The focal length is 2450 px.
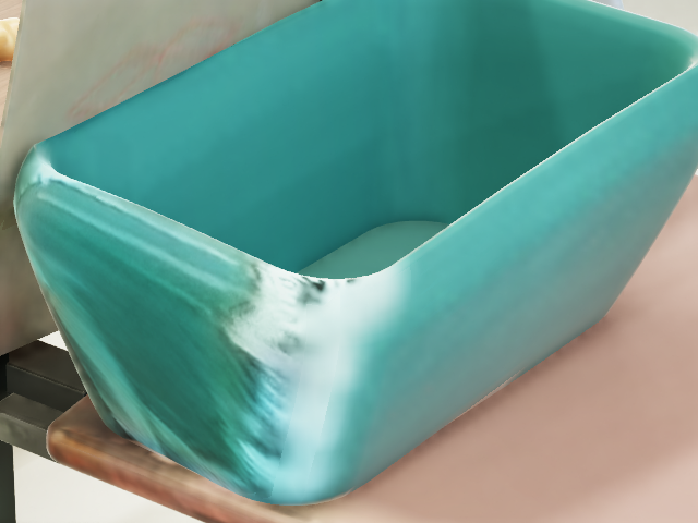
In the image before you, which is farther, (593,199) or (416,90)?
(416,90)

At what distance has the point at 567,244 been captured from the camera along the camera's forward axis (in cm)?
136.5

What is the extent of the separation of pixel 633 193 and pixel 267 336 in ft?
0.89

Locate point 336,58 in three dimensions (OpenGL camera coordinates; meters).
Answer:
(-0.008, 0.127, -1.524)

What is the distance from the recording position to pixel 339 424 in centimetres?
126.5

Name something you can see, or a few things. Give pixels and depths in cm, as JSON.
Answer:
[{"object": "teal tub", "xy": [233, 276], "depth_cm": 125.4}]

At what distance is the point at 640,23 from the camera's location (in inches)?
59.05

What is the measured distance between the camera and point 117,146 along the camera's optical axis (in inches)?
54.24

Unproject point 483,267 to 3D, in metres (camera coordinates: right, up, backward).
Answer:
(0.071, -0.003, -1.296)

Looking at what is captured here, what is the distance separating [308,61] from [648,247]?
237mm

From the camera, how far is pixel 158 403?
4.310 ft

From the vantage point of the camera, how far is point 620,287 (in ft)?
4.88

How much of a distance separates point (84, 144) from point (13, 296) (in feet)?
0.34

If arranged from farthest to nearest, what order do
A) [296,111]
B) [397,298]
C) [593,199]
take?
[296,111] → [593,199] → [397,298]

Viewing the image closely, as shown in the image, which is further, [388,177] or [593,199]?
[388,177]

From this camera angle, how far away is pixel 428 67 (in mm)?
1579

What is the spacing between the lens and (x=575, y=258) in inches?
54.54

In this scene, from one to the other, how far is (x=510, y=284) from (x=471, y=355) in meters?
0.04
